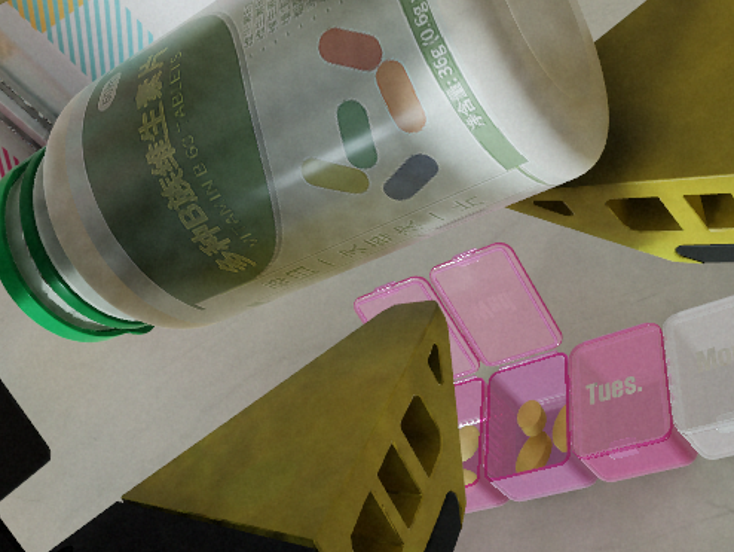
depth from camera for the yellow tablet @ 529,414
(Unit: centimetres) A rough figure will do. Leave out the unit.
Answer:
29
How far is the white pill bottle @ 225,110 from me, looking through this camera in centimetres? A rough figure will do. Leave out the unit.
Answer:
13
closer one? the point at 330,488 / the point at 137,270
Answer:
point at 330,488
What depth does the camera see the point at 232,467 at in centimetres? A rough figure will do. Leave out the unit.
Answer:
15
